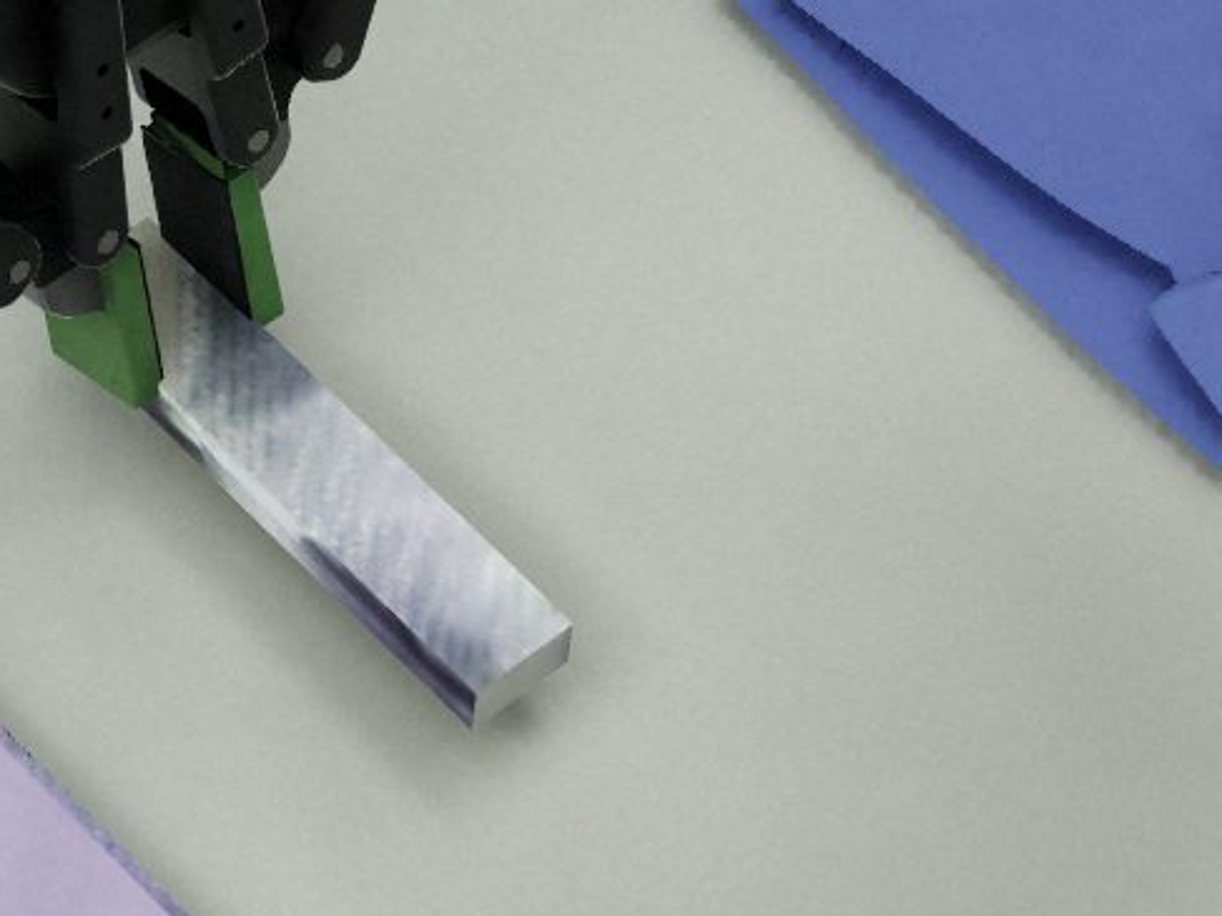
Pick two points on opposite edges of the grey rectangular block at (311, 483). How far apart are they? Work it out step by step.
True size ≈ 2.5 cm
Endpoints: (266, 530), (367, 426)
Size in pixels = √((367 − 266)² + (530 − 426)²) = 145 px
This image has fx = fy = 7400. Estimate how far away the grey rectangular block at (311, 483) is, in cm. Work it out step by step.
Depth = focal length × true size / size in pixels = 7400 × 2.5 / 145 = 127.6 cm
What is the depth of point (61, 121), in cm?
122.4
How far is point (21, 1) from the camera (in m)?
1.21
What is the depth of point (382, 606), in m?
1.25
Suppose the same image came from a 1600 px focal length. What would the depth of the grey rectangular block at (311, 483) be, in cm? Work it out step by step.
Depth = focal length × true size / size in pixels = 1600 × 2.5 / 145 = 27.6 cm
